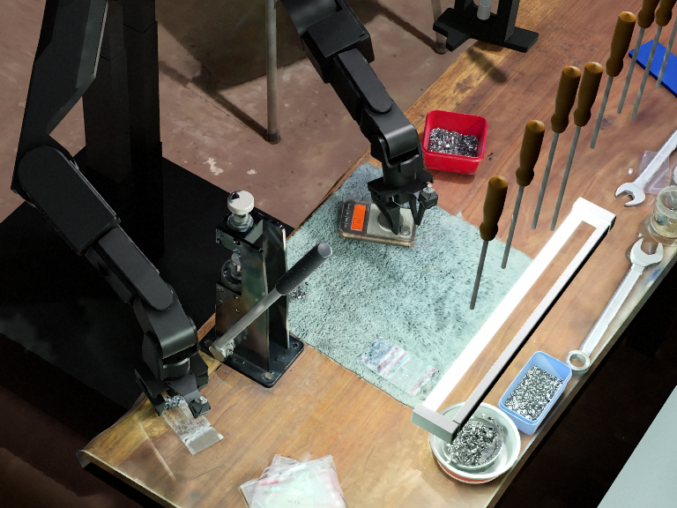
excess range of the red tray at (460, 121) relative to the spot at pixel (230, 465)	1.6 feet
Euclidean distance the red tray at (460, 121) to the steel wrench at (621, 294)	1.5 feet
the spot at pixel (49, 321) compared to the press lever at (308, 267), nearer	the press lever at (308, 267)
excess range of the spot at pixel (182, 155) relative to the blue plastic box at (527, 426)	4.6 feet
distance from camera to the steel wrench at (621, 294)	9.3 feet
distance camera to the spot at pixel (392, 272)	9.3 feet
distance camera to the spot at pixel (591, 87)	6.1 feet
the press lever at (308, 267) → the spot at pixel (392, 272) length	1.7 feet
